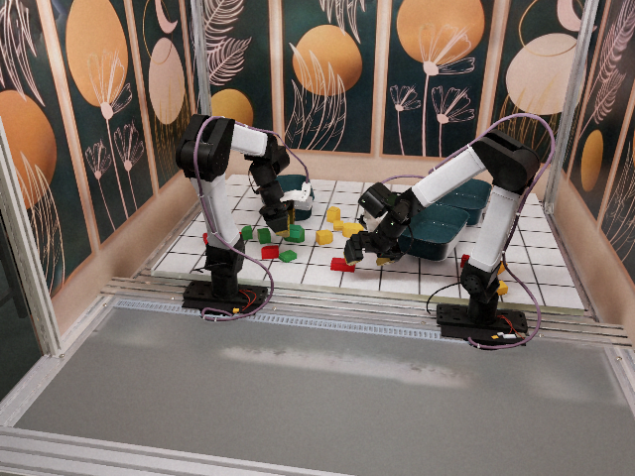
Measured from the camera, the surface at (143, 285) is 142 cm away.
From where the picture was taken, the surface at (472, 322) is about 126 cm away.
In the real scene, the surface at (92, 293) and the surface at (589, 218) are separated by 134 cm, point to point.
Between the surface at (472, 322) and the surface at (143, 285), the distance is 82 cm.
